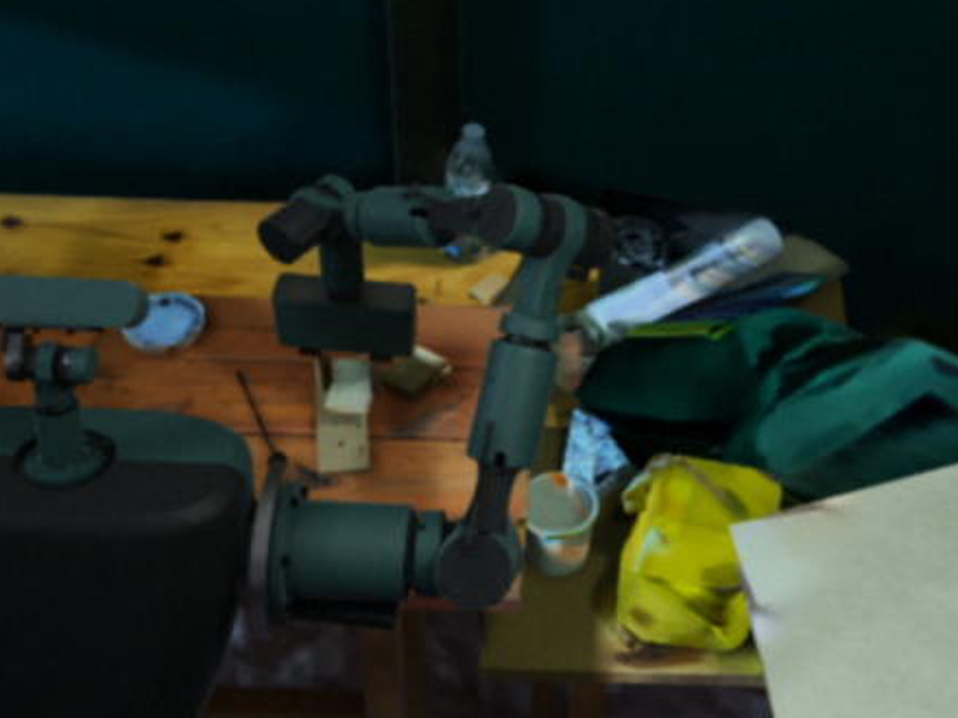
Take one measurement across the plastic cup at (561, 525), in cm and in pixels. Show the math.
Real size: about 12.4 cm
Endpoints: (561, 471), (561, 576)
Apparent size = 576 - 471 = 105 px
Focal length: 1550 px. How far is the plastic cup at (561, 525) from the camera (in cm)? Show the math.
Depth = focal length * real size / apparent size = 1550 * 12.4 / 105 = 183.0 cm
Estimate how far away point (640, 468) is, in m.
1.887
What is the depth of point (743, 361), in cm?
200.8
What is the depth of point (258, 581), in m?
1.427
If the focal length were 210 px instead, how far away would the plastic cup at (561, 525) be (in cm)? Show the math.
Depth = focal length * real size / apparent size = 210 * 12.4 / 105 = 24.8 cm
